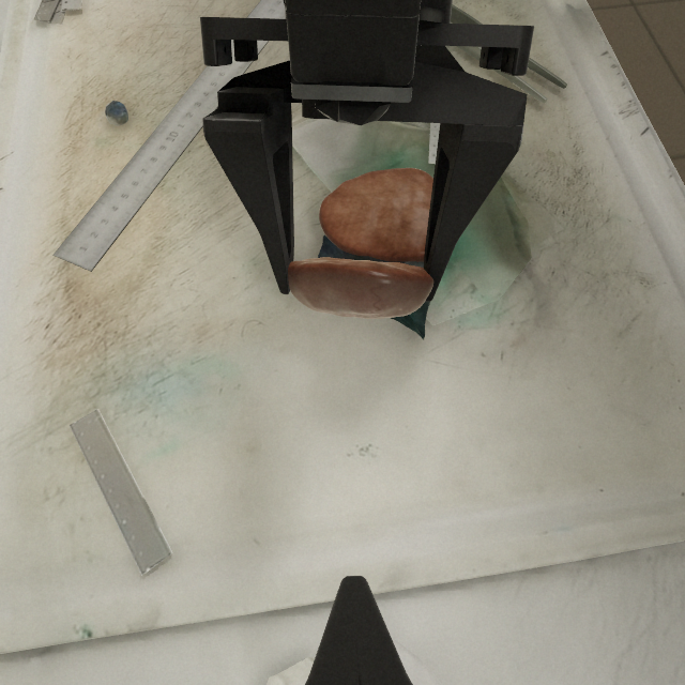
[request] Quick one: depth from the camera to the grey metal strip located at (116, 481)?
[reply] 0.245 m
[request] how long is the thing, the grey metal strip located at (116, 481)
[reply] 0.077 m
